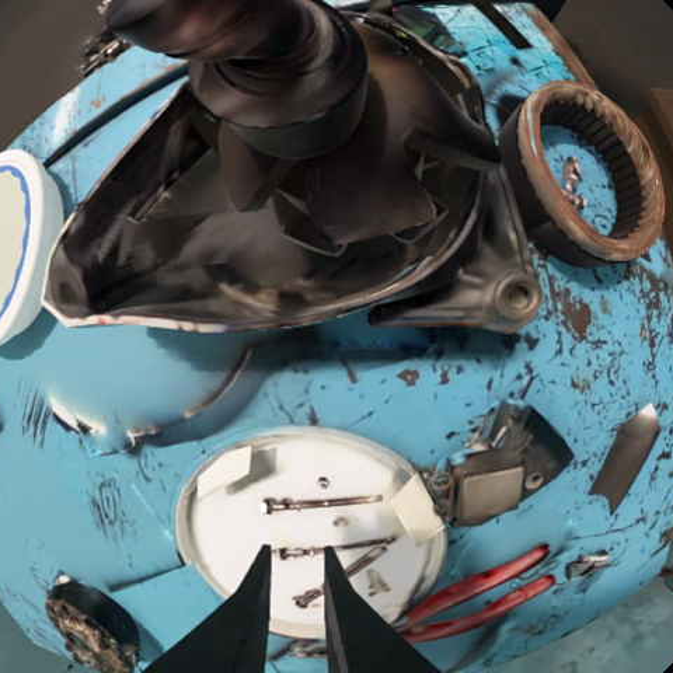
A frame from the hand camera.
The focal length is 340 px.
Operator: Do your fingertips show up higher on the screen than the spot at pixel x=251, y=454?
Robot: No.
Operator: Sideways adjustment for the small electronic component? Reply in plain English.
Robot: About 93 millimeters to the right.
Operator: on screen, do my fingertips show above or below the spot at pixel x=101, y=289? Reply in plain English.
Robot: The fingertips appear below the spot at pixel x=101, y=289 in the picture.
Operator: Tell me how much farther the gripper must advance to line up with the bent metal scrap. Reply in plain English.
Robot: 40 millimeters or so.
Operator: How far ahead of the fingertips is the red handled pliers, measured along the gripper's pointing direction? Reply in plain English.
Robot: 64 millimeters or so.
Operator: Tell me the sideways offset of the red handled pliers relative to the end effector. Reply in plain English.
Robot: Just about 91 millimeters to the right.
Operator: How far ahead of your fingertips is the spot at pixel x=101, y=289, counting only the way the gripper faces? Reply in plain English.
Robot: 27 millimeters from the fingertips.
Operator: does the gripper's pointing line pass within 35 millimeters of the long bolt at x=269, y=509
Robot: Yes
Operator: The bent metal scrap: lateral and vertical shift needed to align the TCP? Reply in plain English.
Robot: Shift 238 millimeters to the right and 24 millimeters up.
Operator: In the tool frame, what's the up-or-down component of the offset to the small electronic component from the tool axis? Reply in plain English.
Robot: Move 10 millimeters up.
